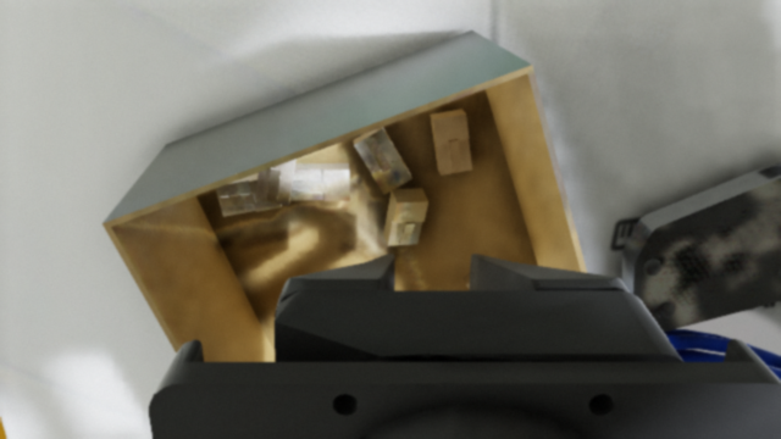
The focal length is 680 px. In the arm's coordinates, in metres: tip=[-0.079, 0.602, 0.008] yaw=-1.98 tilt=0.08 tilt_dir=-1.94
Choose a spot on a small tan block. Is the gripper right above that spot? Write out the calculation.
Small tan block: pixel (409, 207)
Going straight down, the gripper lands at: (417, 226)
Gap right in the image ≈ -0.004 m
Gap up in the image ≈ 0.009 m
Image right, in the arm's axes = (cos(yaw), sin(yaw)) = (cos(-1.98), sin(-1.98)) = (-0.398, -0.917)
Image up, in the arm's axes = (-sin(yaw), cos(yaw)) = (0.917, -0.398)
Move = gap right × image right + gap up × image up = -0.004 × (-0.398, -0.917) + 0.009 × (0.917, -0.398) = (0.010, 0.000) m
Target = tip + move = (-0.079, 0.602) + (0.010, 0.000) = (-0.069, 0.602) m
Distance to move = √(0.010² + 0.000²) = 0.010 m
Lined up (within 0.02 m)? 0.010 < 0.02, so yes
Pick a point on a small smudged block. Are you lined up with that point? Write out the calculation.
Small smudged block: pixel (382, 164)
Going straight down, the gripper lands at: (417, 226)
Gap right in the image ≈ -0.013 m
Gap up in the image ≈ 0.025 m
Image right, in the arm's axes = (cos(yaw), sin(yaw)) = (cos(-1.98), sin(-1.98)) = (-0.398, -0.917)
Image up, in the arm's axes = (-sin(yaw), cos(yaw)) = (0.917, -0.398)
Move = gap right × image right + gap up × image up = -0.013 × (-0.398, -0.917) + 0.025 × (0.917, -0.398) = (0.028, 0.002) m
Target = tip + move = (-0.079, 0.602) + (0.028, 0.002) = (-0.051, 0.604) m
Distance to move = √(0.028² + 0.002²) = 0.028 m
Lined up (within 0.02 m)? 0.028 ≥ 0.02, so no
